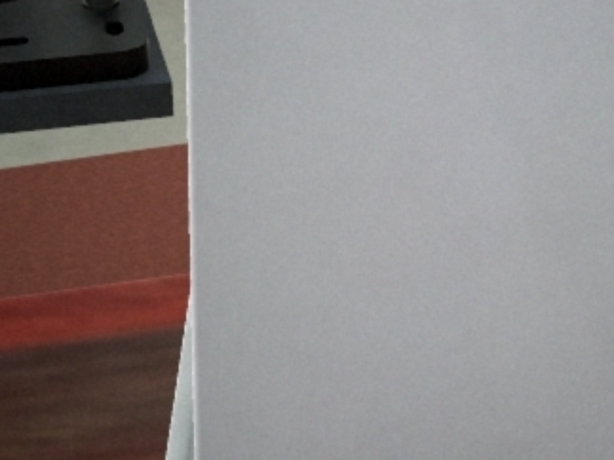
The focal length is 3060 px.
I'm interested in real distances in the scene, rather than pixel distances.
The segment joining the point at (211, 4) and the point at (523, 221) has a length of 64 millimetres.
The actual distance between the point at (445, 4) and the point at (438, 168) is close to 28 millimetres.
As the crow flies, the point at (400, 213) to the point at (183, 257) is 950 millimetres.
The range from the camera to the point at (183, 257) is 1467 millimetres.
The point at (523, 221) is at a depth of 520 millimetres.
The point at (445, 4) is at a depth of 510 millimetres.
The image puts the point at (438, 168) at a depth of 518 millimetres.
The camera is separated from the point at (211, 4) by 511 millimetres.
